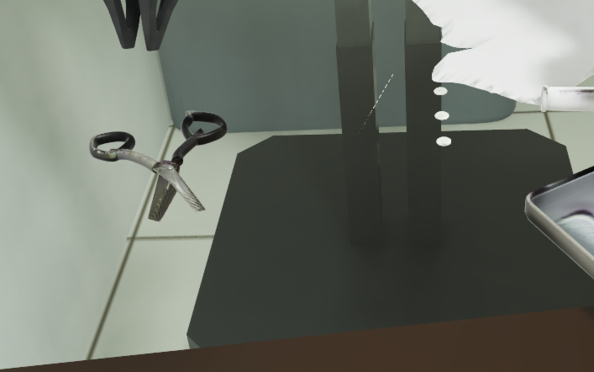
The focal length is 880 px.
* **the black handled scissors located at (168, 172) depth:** 68.4 centimetres
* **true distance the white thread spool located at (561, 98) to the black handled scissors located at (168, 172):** 31.5 centimetres
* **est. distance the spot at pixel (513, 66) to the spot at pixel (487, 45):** 4.4 centimetres
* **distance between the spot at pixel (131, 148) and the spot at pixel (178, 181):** 7.0 centimetres
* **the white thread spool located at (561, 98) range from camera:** 70.0 centimetres
